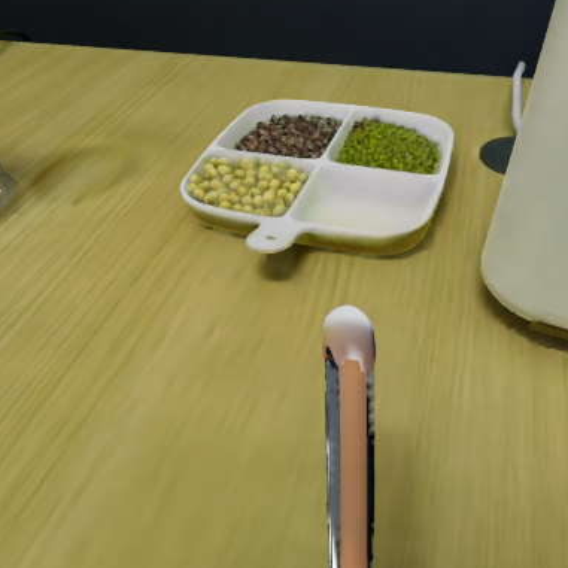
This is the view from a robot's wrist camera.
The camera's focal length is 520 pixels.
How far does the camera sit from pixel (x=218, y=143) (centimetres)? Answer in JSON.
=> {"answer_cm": 38.8}
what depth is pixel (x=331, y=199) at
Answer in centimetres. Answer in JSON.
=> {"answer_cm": 35.1}
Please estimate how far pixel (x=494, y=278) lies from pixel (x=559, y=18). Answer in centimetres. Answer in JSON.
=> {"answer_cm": 10.8}
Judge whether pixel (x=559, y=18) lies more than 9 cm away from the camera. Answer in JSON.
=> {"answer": true}
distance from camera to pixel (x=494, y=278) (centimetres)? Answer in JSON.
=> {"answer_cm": 24.7}
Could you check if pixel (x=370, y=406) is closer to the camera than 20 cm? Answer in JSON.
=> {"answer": true}
